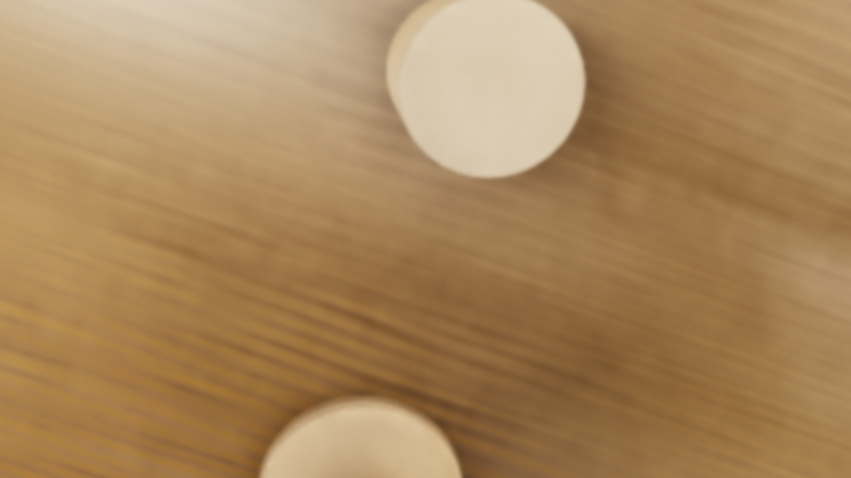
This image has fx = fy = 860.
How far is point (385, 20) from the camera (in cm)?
15.9
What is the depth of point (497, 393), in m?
0.175
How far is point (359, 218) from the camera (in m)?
0.166
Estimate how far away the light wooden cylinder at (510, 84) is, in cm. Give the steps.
Real size ≈ 3.2 cm
Opposite edges: (388, 84), (585, 84)
Size in the image = 585 - 388 = 197 px
Distance = focal length * real size / size in the image = 860 * 3.2 / 197 = 14.0 cm
